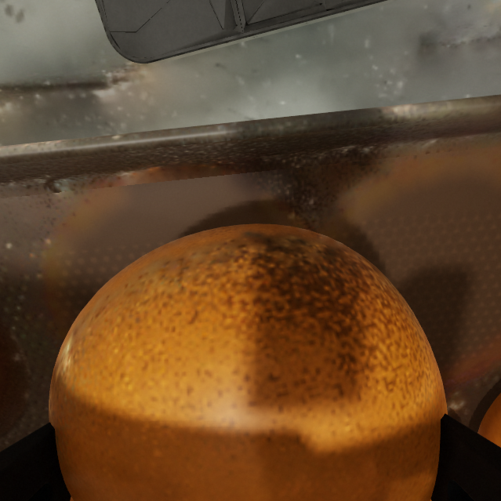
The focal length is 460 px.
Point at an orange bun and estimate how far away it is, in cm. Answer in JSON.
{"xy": [233, 410], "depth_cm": 8.0}
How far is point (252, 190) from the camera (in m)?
0.166
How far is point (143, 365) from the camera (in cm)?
8.4
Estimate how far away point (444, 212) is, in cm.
17.4
